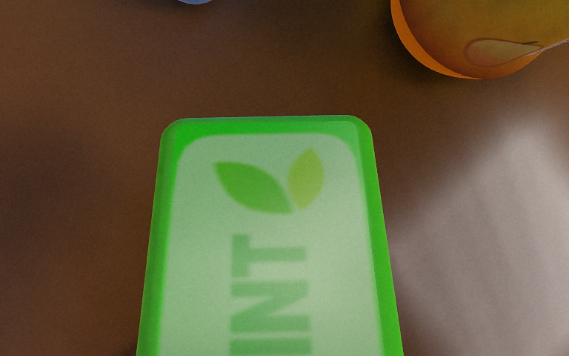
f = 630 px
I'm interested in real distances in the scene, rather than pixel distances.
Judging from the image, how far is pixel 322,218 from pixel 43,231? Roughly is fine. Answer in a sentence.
A straight line from pixel 322,218 to pixel 43,231 would be 13 cm long.
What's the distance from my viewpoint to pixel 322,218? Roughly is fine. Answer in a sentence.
Looking through the camera, pixel 322,218 is about 12 cm away.
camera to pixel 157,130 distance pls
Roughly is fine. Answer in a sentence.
The depth at pixel 157,130 is 23 cm.
